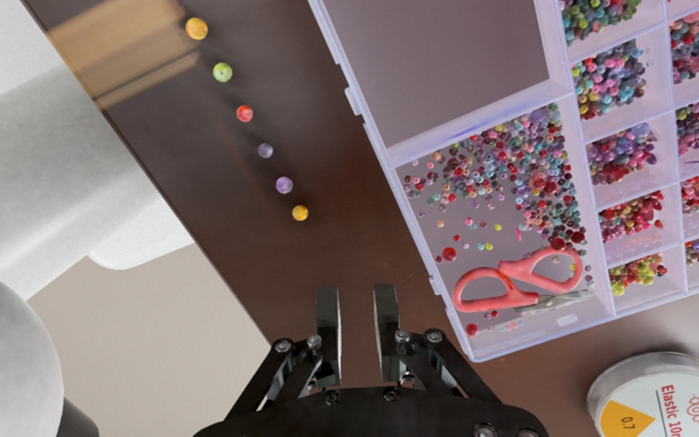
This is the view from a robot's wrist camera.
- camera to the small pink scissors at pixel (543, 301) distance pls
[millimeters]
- 216 mm
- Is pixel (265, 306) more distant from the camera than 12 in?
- No
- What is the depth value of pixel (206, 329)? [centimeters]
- 125.0 cm
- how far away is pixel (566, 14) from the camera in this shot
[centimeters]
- 15.3 cm
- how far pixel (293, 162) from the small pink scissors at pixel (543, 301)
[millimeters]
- 135 mm
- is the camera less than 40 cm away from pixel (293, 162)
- Yes
